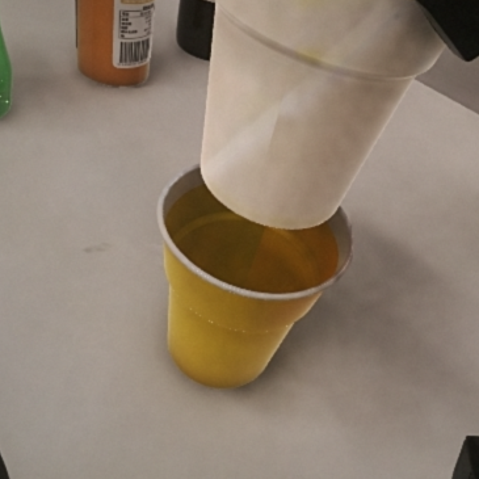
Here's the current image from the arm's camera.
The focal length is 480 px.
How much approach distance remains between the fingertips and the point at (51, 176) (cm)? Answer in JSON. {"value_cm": 19.6}
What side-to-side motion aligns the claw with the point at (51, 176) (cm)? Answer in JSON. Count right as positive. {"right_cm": -12.0}
